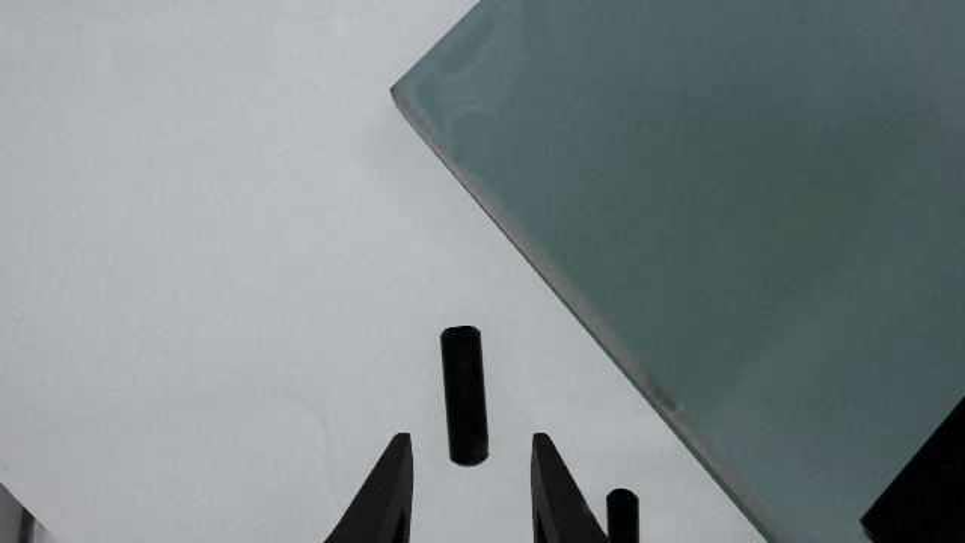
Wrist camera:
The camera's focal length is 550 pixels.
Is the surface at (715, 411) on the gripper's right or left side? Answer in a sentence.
The lateral correction needed for the surface at (715, 411) is to the right.

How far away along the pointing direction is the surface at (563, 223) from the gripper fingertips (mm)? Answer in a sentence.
Along the tool axis, the surface at (563, 223) sits beyond the tool tip by 57 mm.

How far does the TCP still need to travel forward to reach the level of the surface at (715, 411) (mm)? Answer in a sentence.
Only counting the approach direction, the surface at (715, 411) is forward of the fingertip plane by 26 mm.

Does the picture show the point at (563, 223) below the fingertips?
No.

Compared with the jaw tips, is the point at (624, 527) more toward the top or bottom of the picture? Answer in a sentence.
The point at (624, 527) is closer to the bottom edge than the jaw tips.

